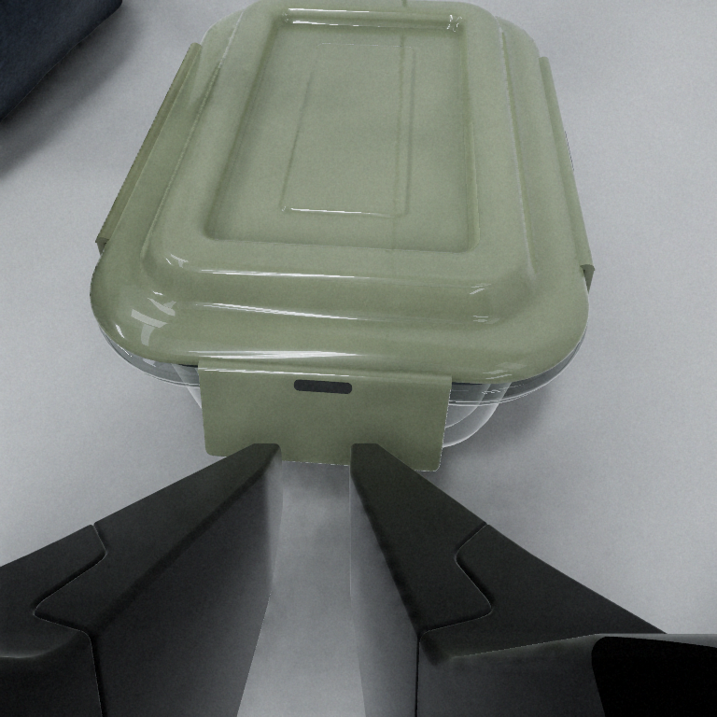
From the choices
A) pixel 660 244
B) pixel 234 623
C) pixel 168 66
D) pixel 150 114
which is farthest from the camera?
pixel 168 66

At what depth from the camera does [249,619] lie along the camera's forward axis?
2.64 inches

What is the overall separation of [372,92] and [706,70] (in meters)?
0.206

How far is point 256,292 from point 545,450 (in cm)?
9.1

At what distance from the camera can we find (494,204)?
116mm

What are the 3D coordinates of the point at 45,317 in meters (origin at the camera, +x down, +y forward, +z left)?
(-0.013, 0.179, 0.098)

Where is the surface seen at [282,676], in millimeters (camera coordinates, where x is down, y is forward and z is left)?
(68, 123, 16)

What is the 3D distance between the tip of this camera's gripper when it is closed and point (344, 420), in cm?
1.8

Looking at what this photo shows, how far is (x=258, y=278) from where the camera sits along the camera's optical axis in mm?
106

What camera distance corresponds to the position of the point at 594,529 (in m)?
0.141

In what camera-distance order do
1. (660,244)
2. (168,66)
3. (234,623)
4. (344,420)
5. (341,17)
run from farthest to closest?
(168,66)
(660,244)
(341,17)
(344,420)
(234,623)

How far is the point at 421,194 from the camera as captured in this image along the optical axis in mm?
124

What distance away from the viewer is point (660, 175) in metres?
0.220

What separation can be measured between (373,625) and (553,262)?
0.278 feet

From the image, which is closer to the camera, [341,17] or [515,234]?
[515,234]

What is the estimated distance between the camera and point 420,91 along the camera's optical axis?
0.482 ft

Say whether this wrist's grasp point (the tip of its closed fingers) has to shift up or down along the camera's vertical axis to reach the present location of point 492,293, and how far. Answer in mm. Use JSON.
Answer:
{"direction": "up", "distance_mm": 30}

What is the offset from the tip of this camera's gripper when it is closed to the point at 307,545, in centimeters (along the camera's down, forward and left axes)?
(2.7, 5.1, 0.6)

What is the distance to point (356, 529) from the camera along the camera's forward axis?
0.217ft

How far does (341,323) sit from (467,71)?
0.085m

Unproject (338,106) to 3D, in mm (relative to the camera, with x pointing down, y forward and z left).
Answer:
(-62, 142, 5)

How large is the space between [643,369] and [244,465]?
5.41 inches

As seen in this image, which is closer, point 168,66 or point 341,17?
point 341,17

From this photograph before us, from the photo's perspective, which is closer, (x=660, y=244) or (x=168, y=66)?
(x=660, y=244)

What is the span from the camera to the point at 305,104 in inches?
5.61

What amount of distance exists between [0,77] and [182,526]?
23.7 centimetres

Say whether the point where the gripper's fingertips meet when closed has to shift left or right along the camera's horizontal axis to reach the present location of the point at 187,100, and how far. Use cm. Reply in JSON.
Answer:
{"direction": "left", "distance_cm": 3.8}
